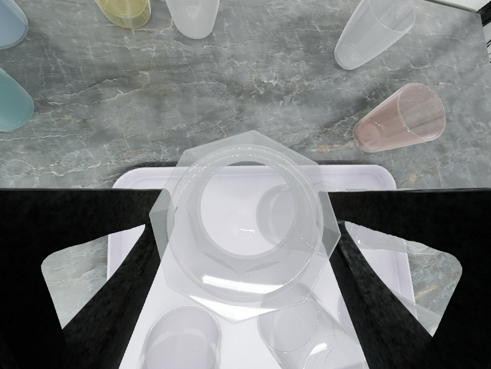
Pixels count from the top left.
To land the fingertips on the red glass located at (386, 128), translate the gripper 17.7 cm to the right, 3.1 cm up and 16.0 cm forward.
